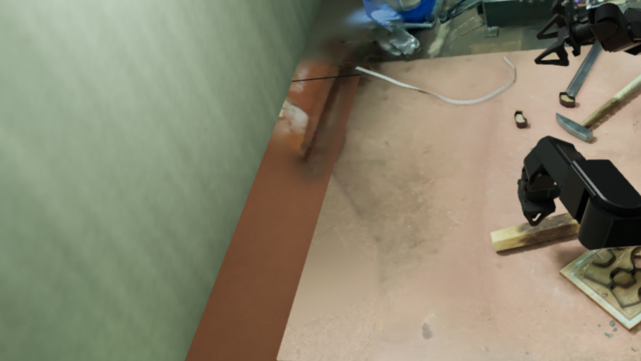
Tell me the distance from the viewpoint to the grey metal strip located at (587, 67). Reply in plain English.
=> Looks like 7.3 feet.
Point (311, 201) is less than 3.6 feet from camera, true? Answer yes or no.
=> No.
how far behind the wooden panel located at (611, 278), depth-wise, is point (240, 276)? Reply in plain English.
=> Estimated 1.4 feet.
